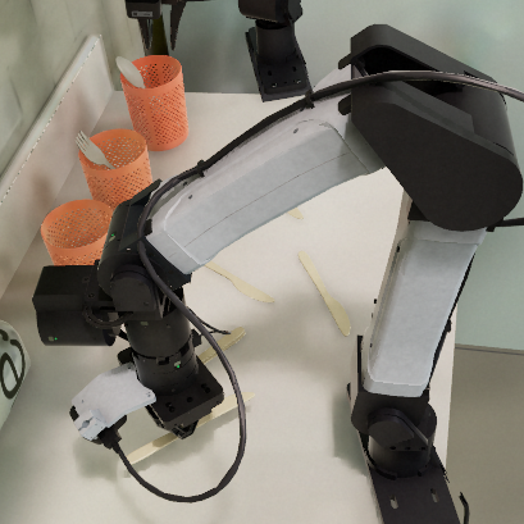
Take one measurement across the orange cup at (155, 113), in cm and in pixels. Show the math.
Physical span ≈ 13.9 cm
Opposite edges: (148, 56), (160, 150)
Span in the image = √((160 − 148)² + (150 − 56)²) = 95 px
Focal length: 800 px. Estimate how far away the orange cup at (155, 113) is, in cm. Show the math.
Distance = focal length × physical span ÷ span in the image = 800 × 13.9 ÷ 95 = 117.1 cm
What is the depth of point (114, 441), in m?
0.74
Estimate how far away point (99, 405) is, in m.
0.75
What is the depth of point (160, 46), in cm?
150.9
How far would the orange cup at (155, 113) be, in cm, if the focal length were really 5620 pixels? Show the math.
Distance = focal length × physical span ÷ span in the image = 5620 × 13.9 ÷ 95 = 822.3 cm
